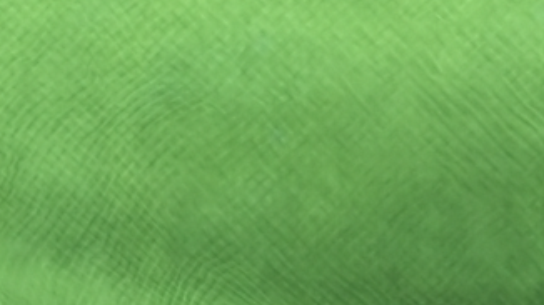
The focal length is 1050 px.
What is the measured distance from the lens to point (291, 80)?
0.630ft

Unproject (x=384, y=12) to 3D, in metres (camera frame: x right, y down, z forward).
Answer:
(0.020, -0.025, 0.187)

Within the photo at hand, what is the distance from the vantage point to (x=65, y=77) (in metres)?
0.199

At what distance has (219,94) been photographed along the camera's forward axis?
0.642ft

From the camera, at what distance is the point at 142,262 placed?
0.673 ft

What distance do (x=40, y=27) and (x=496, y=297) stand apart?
0.322 ft

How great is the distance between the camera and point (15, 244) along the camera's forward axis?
0.207 m

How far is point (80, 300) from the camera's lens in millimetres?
209

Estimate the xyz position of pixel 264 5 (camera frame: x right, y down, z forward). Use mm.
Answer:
(-1, -26, 188)

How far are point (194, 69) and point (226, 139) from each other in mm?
14

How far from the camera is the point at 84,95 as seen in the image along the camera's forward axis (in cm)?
19.9

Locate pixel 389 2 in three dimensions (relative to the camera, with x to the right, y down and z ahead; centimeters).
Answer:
(2.1, -2.7, 18.6)

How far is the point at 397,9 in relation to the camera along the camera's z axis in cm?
18.6

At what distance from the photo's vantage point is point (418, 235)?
0.628 feet

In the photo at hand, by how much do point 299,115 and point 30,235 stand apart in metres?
0.057
